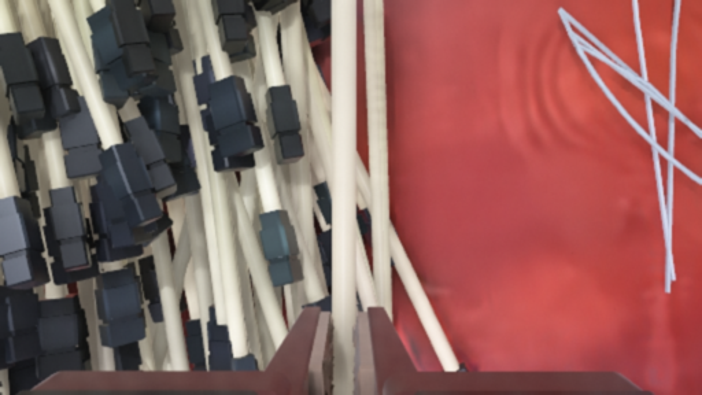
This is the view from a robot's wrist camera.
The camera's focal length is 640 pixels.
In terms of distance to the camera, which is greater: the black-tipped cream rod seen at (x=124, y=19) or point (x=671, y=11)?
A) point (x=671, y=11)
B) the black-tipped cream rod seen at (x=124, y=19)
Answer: A)
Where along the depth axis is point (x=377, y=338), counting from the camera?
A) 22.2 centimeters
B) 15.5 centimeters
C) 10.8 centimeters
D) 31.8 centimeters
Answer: C)
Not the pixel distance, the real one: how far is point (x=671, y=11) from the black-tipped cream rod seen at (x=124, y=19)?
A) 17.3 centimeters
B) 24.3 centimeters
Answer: A)
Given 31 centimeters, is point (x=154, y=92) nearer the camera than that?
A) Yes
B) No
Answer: A)
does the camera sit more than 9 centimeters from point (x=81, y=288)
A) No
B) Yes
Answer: B)
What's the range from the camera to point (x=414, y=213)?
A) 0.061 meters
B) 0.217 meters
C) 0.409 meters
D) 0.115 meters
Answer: B)
